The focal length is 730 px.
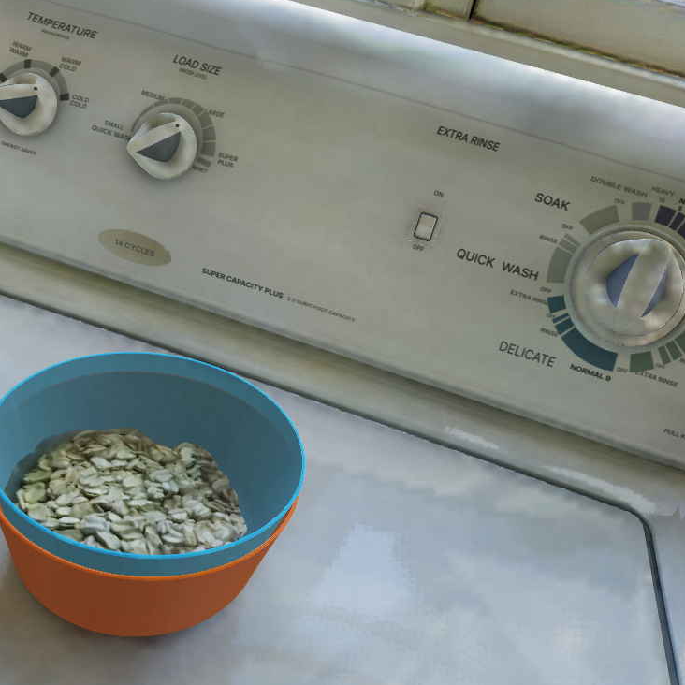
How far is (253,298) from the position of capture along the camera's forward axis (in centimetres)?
44.5

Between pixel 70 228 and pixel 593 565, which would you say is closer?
pixel 593 565

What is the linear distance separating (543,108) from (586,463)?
21.0cm

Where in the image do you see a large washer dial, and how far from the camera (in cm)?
(643, 289), 40.0 cm

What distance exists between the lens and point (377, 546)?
33.3 cm

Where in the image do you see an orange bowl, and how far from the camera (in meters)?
(211, 591), 0.249 meters

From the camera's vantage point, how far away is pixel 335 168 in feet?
1.43

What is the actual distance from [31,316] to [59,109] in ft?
0.43

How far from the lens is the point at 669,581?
0.37 meters

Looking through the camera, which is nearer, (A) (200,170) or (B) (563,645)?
(B) (563,645)

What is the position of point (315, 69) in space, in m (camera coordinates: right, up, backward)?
(-0.017, 0.165, -0.447)

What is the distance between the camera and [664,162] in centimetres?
43.1

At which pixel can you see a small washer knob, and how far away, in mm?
[27,110], 443 mm

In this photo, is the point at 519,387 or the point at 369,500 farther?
the point at 519,387

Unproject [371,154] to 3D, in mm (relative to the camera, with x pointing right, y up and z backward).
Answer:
(16, 111, -436)

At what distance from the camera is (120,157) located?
447 mm

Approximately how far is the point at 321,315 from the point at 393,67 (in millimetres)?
155

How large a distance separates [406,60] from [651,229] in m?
0.17

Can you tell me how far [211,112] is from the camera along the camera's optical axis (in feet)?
1.46

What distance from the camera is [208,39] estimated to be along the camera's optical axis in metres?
0.45
